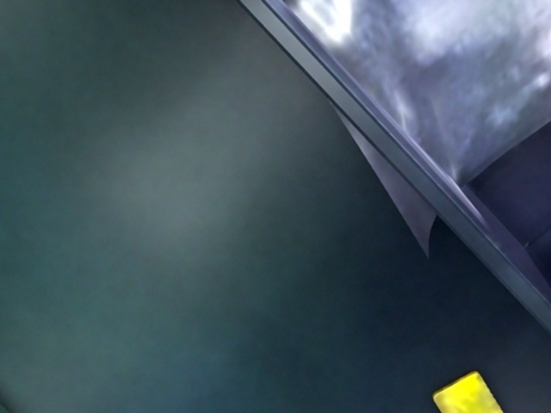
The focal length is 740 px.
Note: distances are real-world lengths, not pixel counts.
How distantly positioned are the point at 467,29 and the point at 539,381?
0.448 ft

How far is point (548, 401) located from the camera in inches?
10.59

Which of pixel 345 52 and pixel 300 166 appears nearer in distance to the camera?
pixel 345 52

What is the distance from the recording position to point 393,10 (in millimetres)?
200

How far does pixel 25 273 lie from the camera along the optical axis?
258mm

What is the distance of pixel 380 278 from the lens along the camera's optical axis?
10.13 inches

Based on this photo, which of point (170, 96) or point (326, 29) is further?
point (170, 96)

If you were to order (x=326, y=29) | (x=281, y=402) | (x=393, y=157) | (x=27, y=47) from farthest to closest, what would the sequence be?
1. (x=281, y=402)
2. (x=27, y=47)
3. (x=326, y=29)
4. (x=393, y=157)

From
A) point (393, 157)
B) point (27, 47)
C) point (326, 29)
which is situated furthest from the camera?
point (27, 47)

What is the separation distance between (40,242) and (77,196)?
0.84 inches

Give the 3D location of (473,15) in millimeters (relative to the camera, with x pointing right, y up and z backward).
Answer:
(54, 52, -201)

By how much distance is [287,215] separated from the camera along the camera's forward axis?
25.2 cm

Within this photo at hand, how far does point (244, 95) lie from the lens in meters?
0.241

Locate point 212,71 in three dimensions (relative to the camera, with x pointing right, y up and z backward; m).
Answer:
(-0.020, 0.044, -0.240)

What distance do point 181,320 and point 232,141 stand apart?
0.220 ft

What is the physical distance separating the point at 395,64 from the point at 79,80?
104 millimetres

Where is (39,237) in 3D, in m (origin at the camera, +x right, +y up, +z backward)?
(-0.081, -0.011, -0.255)

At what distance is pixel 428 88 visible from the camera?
207 millimetres

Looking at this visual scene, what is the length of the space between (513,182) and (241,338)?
10.8 cm

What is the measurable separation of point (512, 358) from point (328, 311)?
69mm

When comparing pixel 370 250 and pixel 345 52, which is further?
pixel 370 250

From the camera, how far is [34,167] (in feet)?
0.815

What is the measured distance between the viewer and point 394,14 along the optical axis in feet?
0.656
